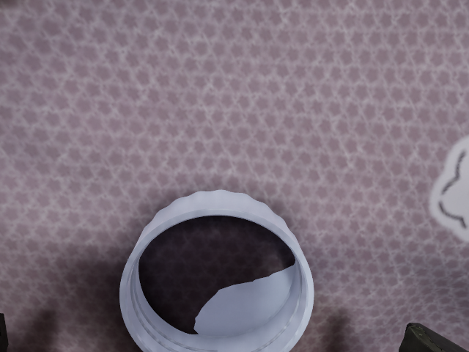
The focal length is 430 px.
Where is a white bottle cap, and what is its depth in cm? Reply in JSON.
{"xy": [275, 317], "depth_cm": 13.1}
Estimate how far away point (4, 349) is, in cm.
9.4
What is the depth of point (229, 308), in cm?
13.1
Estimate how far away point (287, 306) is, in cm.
12.8
